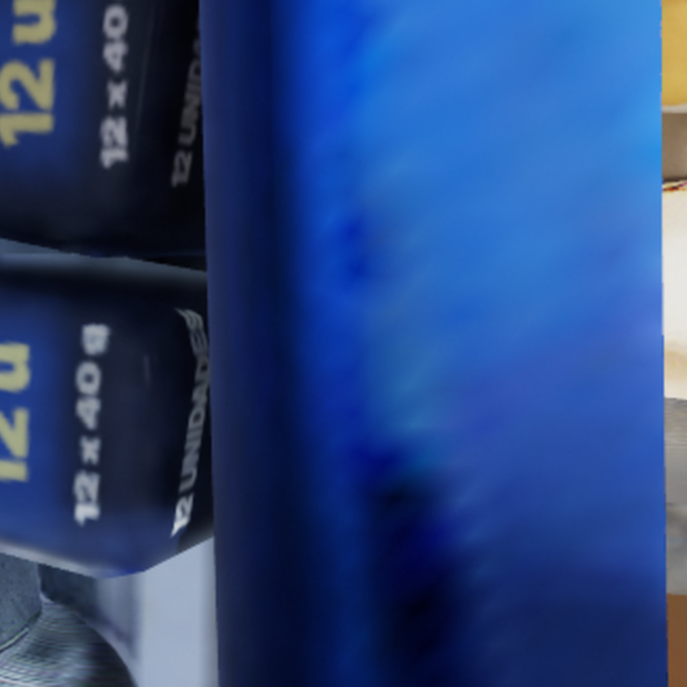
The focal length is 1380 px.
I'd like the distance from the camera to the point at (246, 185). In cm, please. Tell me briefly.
5.6 cm or so.
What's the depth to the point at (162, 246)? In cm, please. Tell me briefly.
I'd say 44.2 cm.
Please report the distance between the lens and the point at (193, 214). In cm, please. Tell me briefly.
Maybe 44.9 cm.
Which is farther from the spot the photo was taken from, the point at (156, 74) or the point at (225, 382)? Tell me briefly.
The point at (156, 74) is more distant.
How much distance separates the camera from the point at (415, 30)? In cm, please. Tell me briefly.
That's 5.0 cm.
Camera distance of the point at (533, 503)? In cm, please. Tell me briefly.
5.1 cm from the camera.
